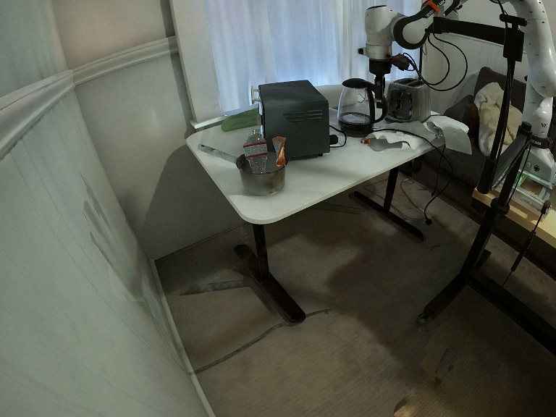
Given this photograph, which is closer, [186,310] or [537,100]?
[537,100]

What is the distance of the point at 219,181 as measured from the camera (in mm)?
897

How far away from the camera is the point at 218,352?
116.1 centimetres

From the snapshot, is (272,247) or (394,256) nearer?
(394,256)

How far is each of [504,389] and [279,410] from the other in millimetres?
1019

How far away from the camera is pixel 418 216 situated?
174.8cm

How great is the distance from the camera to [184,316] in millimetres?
1331

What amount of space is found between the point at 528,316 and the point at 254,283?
1397mm

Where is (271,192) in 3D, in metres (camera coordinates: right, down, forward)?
(-0.017, -0.046, 0.795)

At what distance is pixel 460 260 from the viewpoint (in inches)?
54.96

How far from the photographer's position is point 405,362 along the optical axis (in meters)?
1.013

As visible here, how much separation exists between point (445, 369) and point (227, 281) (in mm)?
1202

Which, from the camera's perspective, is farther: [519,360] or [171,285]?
[171,285]

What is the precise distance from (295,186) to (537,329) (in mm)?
1239

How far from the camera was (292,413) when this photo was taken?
91.2cm

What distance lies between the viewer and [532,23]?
45.3 centimetres

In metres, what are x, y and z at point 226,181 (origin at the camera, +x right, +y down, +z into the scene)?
(-0.165, -0.088, 0.892)
